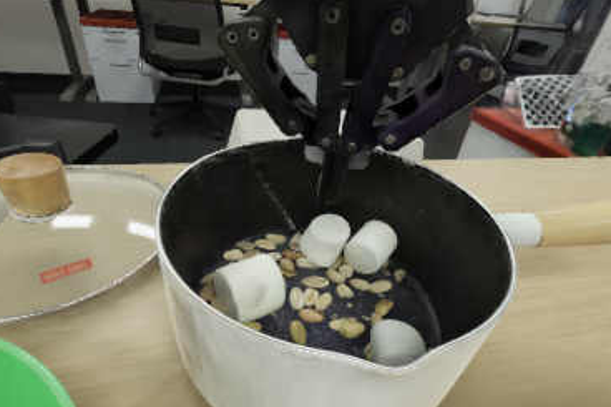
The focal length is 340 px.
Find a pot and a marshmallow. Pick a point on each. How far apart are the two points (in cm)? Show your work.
Pot: pixel (462, 250), depth ≈ 19.3 cm
Marshmallow: pixel (322, 245), depth ≈ 22.3 cm
Offset across the image ≈ 7.7 cm
Depth offset = 22.3 - 19.3 = 3.0 cm
Total distance = √(offset across the image² + depth offset²) = √(7.7² + 3.0²) = 8.3 cm
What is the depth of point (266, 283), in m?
0.188
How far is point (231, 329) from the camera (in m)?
0.106
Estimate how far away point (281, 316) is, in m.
0.203
